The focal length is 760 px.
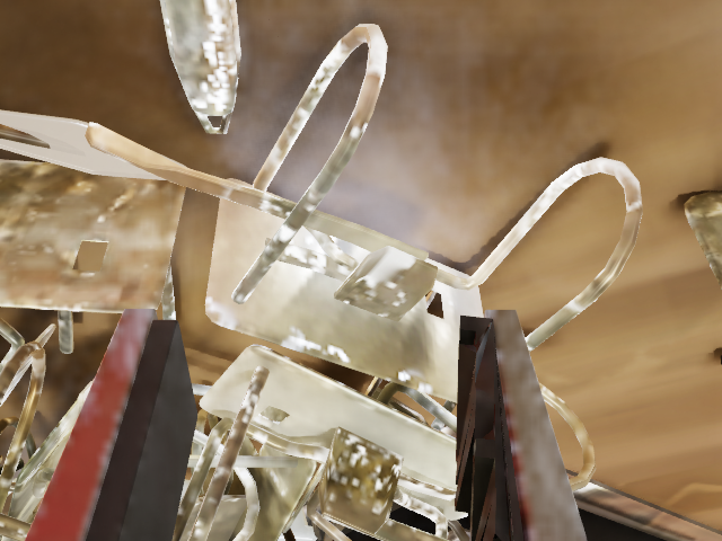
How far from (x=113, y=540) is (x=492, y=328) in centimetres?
4.8

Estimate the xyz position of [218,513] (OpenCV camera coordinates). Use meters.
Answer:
(-0.053, 0.090, 0.283)

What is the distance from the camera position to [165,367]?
3.51 inches

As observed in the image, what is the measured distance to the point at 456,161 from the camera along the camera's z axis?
22.6cm

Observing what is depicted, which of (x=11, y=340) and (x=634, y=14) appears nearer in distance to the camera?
(x=634, y=14)

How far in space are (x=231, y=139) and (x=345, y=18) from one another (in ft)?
0.167

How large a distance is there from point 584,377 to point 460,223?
11.2 centimetres

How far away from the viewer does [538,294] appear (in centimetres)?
27.6

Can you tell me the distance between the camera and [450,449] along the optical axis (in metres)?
0.214

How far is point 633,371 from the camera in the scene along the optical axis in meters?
0.316

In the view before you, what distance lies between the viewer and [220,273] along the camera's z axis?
0.203 meters

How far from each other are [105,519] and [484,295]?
21.5 centimetres

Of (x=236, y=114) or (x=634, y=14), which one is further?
(x=236, y=114)

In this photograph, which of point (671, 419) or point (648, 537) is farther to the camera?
point (648, 537)

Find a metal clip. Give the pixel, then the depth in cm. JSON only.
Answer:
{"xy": [274, 290], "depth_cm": 21.0}

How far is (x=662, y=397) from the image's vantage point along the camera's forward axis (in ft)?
1.091

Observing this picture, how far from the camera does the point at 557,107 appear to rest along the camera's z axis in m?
0.211

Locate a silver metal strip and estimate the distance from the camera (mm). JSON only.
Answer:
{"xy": [217, 46], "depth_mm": 191}

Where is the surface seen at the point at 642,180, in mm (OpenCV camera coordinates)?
(86, -27, 233)
